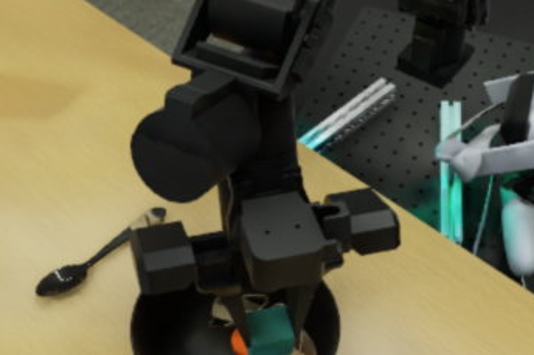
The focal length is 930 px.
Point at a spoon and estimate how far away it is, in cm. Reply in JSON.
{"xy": [72, 275], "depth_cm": 88.5}
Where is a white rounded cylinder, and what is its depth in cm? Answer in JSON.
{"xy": [520, 211], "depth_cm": 99.8}
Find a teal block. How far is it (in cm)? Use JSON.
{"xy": [267, 341], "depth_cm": 69.5}
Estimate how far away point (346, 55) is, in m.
1.293
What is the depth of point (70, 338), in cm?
84.2
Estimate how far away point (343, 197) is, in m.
0.679
